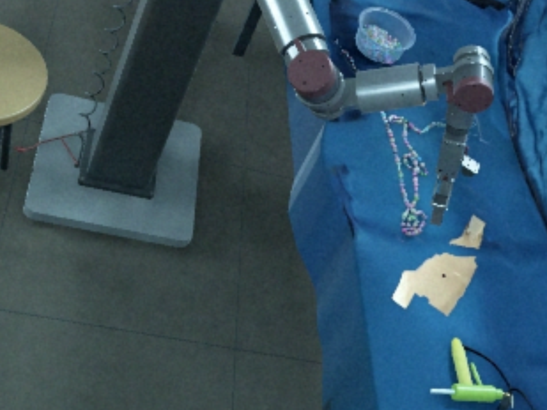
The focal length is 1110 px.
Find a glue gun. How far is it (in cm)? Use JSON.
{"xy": [464, 384], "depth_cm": 198.9}
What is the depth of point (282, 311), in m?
2.884
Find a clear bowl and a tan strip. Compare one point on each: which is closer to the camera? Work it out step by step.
Clear bowl: at (392, 20), depth ≈ 262.5 cm
Tan strip: at (457, 281), depth ≈ 218.2 cm
Depths: 218.2 < 262.5
Closer: tan strip
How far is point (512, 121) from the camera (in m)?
2.577
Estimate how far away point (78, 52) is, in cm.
323.7
